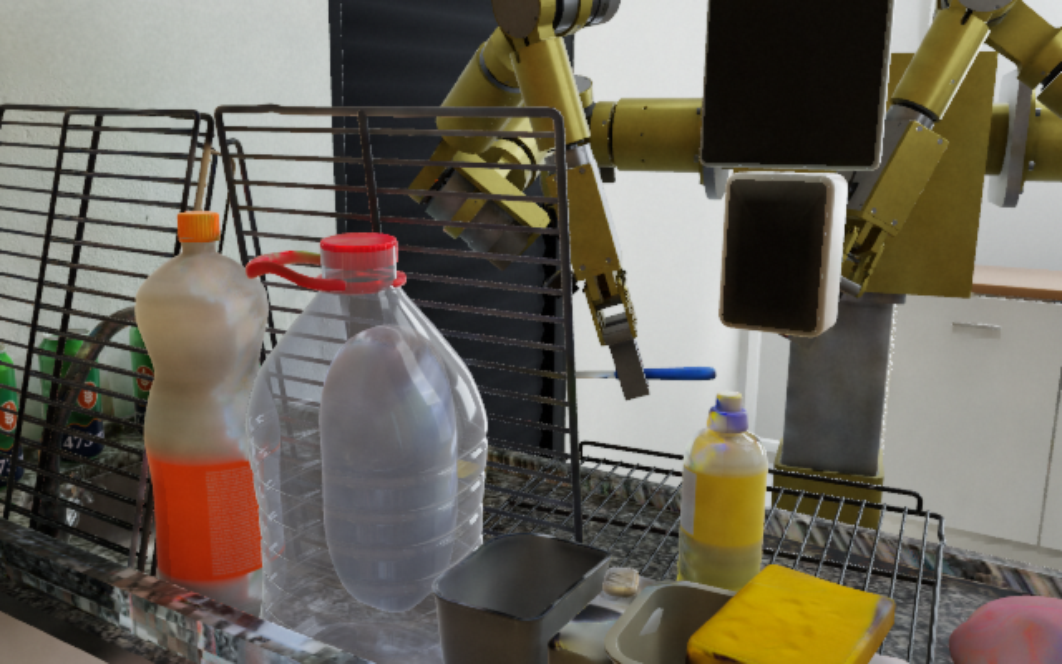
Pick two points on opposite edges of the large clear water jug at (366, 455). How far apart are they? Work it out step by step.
True size ≈ 15.8 cm
Edge pixels: (248, 455), (487, 455)
Size in pixels = 487 - 248 = 239 px
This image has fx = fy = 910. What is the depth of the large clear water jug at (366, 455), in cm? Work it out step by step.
Distance = focal length × true size / size in pixels = 910 × 15.8 / 239 = 60.2 cm
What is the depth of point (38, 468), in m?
0.802
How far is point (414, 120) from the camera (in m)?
1.777
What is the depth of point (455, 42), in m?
1.871
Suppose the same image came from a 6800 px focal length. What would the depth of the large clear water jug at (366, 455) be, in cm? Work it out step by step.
Distance = focal length × true size / size in pixels = 6800 × 15.8 / 239 = 449.5 cm
